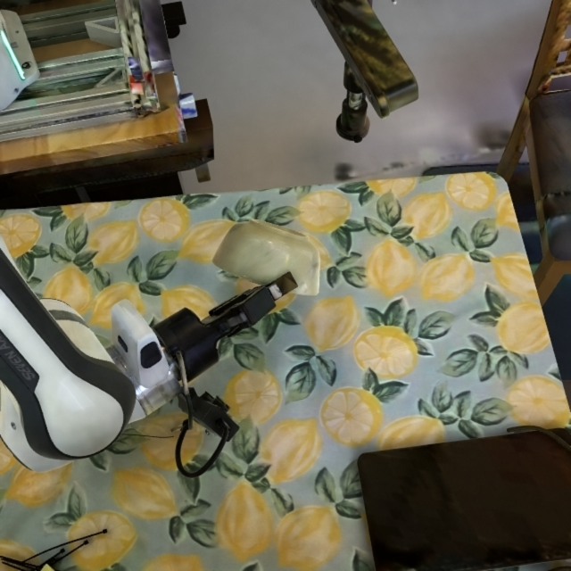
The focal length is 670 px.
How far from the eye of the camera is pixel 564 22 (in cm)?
132.5

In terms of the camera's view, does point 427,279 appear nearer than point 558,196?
Yes

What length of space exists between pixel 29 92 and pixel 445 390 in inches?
29.43

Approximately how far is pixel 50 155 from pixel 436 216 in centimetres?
57.3

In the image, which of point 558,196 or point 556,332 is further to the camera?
point 556,332

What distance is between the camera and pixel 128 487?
0.806 metres

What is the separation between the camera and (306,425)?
83.8 centimetres

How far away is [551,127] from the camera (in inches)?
55.82

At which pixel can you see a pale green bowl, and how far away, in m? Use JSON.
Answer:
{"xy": [252, 258], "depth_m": 0.808}

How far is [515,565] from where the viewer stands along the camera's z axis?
744mm

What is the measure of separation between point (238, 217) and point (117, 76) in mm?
284

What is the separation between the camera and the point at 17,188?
1.054 meters

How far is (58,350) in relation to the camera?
545 millimetres

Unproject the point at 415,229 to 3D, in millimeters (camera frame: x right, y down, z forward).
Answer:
(188, -81, 972)

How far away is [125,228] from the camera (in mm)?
989

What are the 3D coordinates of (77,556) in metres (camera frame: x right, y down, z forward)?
(-0.240, 0.312, 0.774)

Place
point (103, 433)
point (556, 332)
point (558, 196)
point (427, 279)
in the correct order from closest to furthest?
point (103, 433) < point (427, 279) < point (558, 196) < point (556, 332)

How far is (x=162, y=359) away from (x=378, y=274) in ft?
1.186
